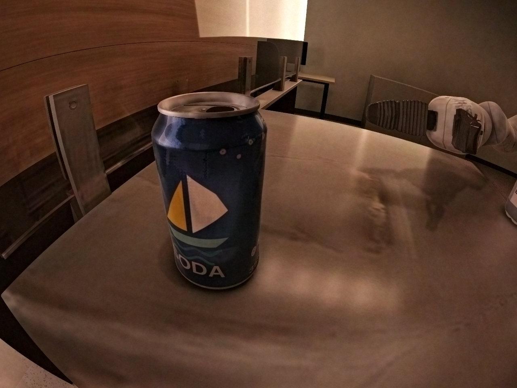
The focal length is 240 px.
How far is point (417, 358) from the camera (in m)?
0.112
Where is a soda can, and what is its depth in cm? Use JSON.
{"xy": [200, 176], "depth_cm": 10.9}
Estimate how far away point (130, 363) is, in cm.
10.5
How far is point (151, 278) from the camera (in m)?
0.162
